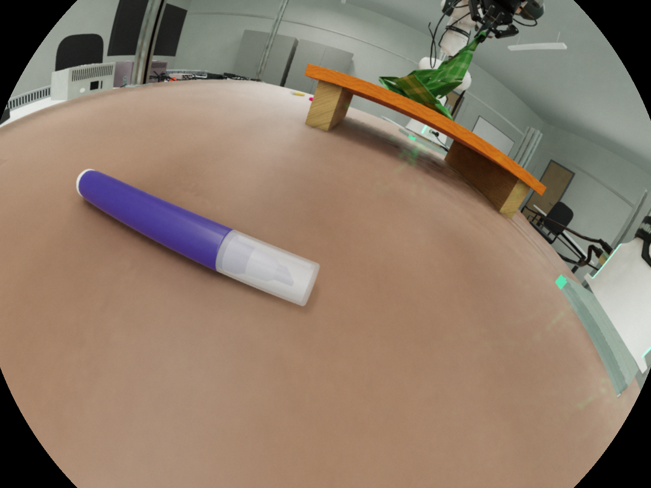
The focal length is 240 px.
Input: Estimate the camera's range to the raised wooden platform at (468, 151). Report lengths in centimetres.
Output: It's 56 centimeters away.
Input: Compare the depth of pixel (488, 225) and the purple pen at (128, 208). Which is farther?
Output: It's pixel (488, 225).
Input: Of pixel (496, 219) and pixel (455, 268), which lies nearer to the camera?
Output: Pixel (455, 268) sits closer.
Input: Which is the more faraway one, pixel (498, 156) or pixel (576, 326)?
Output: I'd go with pixel (498, 156).
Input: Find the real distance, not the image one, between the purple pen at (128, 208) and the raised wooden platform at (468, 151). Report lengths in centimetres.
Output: Roughly 73 centimeters in a straight line.
